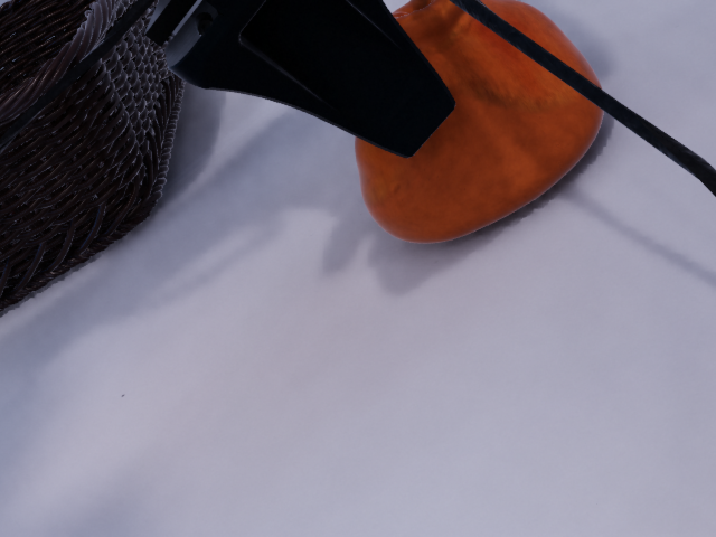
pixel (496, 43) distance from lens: 28.8 cm
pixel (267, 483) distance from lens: 26.2 cm
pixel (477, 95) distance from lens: 28.0 cm
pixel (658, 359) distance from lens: 21.9 cm
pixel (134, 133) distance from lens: 46.2 cm
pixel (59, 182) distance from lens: 43.3 cm
